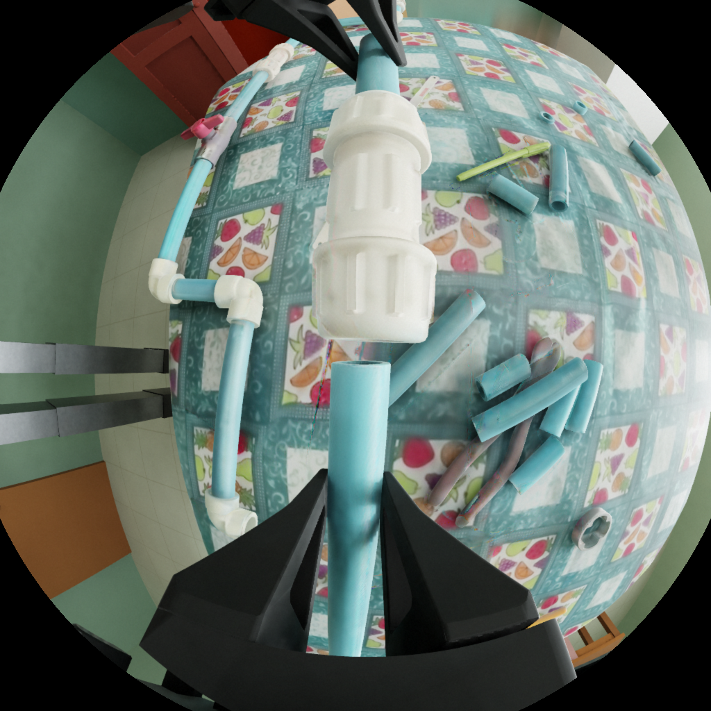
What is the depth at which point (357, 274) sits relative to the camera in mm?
68

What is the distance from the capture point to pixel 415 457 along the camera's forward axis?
211 mm

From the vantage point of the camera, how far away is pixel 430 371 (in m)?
0.211

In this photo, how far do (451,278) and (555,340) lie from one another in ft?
0.364

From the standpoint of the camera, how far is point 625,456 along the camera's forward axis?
17.1 cm

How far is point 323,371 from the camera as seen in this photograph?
0.739ft

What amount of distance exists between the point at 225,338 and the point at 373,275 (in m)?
0.219

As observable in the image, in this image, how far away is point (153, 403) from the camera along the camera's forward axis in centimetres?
42.5

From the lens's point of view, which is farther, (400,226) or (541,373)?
(541,373)

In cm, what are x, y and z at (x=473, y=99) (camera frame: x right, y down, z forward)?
(14.8, -32.3, 20.6)

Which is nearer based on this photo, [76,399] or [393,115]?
[393,115]

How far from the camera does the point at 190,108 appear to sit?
2.762 ft

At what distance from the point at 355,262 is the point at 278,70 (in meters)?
0.469

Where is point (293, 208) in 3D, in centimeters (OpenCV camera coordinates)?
(-6.2, -14.6, 23.5)

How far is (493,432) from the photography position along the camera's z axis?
176 mm

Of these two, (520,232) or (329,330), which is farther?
(520,232)

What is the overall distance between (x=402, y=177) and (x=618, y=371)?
0.279m
